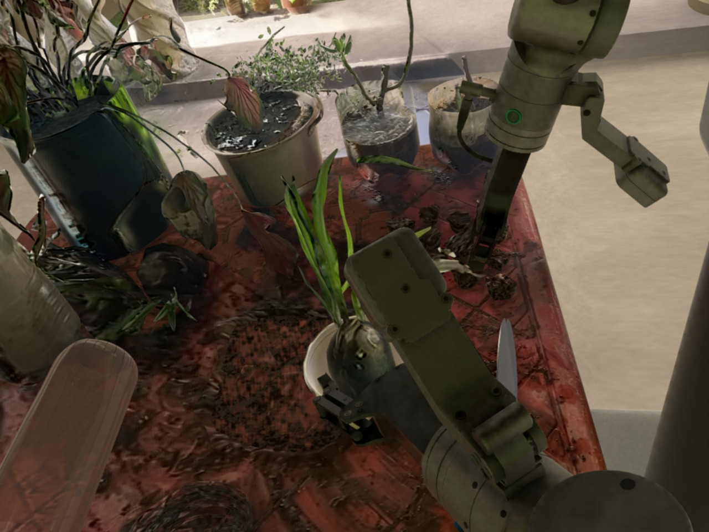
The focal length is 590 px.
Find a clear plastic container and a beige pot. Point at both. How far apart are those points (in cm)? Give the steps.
Clear plastic container: pixel (87, 407), depth ~ 56.8 cm
Beige pot: pixel (221, 133), depth ~ 85.2 cm
Gap across the image ~ 33.3 cm
Depth gap = 85.2 - 56.8 = 28.4 cm
Straight-line distance = sqrt(gap across the image**2 + depth gap**2) = sqrt(33.3**2 + 28.4**2) = 43.8 cm
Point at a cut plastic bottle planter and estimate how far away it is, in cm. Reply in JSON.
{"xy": [386, 126], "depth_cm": 78.1}
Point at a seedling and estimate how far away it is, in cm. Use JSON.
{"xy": [352, 341], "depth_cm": 51.5}
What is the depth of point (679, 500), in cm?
74.7
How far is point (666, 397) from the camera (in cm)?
70.9
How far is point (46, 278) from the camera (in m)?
0.68
